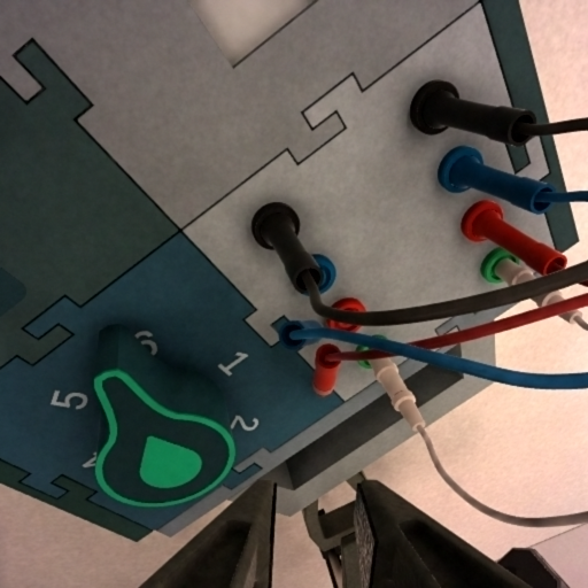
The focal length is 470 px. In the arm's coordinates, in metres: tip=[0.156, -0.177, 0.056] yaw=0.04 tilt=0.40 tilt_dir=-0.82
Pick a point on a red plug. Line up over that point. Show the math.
Red plug: at (326, 387)
Spot straight below the gripper: (257, 335)
Error right in the image ≈ 0.019 m
Error up in the image ≈ -0.014 m
Image right, in the arm's axes = (cos(yaw), sin(yaw)) = (cos(0.04), sin(0.04)) = (0.999, 0.040)
Image up, in the arm's axes = (-sin(yaw), cos(yaw)) = (-0.040, 0.999)
Move = error right × image right + error up × image up = 0.019 × (0.999, 0.040) + (-0.014) × (-0.040, 0.999) = (0.020, -0.013) m
New position = tip + move = (0.156, -0.177) + (0.020, -0.013) = (0.176, -0.190) m
Distance to move = √(0.020² + (-0.013)²) = 0.024 m
Already lined up (within 0.02 m)? 0.024 ≥ 0.02, so no
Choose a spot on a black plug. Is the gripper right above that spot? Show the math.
Black plug: at (442, 113)
Spot straight below the gripper: (257, 335)
Error right in the image ≈ 0.051 m
Error up in the image ≈ 0.071 m
Image right, in the arm's axes = (cos(yaw), sin(yaw)) = (cos(0.04), sin(0.04)) = (0.999, 0.040)
Image up, in the arm's axes = (-sin(yaw), cos(yaw)) = (-0.040, 0.999)
Move = error right × image right + error up × image up = 0.051 × (0.999, 0.040) + 0.071 × (-0.040, 0.999) = (0.048, 0.073) m
New position = tip + move = (0.156, -0.177) + (0.048, 0.073) = (0.204, -0.104) m
Distance to move = √(0.048² + 0.073²) = 0.087 m
Lined up (within 0.02 m)? 0.087 ≥ 0.02, so no
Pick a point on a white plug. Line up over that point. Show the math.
White plug: at (394, 388)
Spot straight below the gripper: (257, 335)
Error right in the image ≈ 0.041 m
Error up in the image ≈ -0.015 m
Image right, in the arm's axes = (cos(yaw), sin(yaw)) = (cos(0.04), sin(0.04)) = (0.999, 0.040)
Image up, in the arm's axes = (-sin(yaw), cos(yaw)) = (-0.040, 0.999)
Move = error right × image right + error up × image up = 0.041 × (0.999, 0.040) + (-0.015) × (-0.040, 0.999) = (0.042, -0.013) m
New position = tip + move = (0.156, -0.177) + (0.042, -0.013) = (0.198, -0.190) m
Distance to move = √(0.042² + (-0.013)²) = 0.044 m
Already lined up (within 0.02 m)? 0.044 ≥ 0.02, so no
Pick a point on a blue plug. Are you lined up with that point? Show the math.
Blue plug: at (476, 179)
Spot straight below the gripper: (257, 335)
Error right in the image ≈ 0.063 m
Error up in the image ≈ 0.054 m
Image right, in the arm's axes = (cos(yaw), sin(yaw)) = (cos(0.04), sin(0.04)) = (0.999, 0.040)
Image up, in the arm's axes = (-sin(yaw), cos(yaw)) = (-0.040, 0.999)
Move = error right × image right + error up × image up = 0.063 × (0.999, 0.040) + 0.054 × (-0.040, 0.999) = (0.061, 0.056) m
New position = tip + move = (0.156, -0.177) + (0.061, 0.056) = (0.217, -0.121) m
Distance to move = √(0.061² + 0.056²) = 0.083 m
Lined up (within 0.02 m)? 0.083 ≥ 0.02, so no
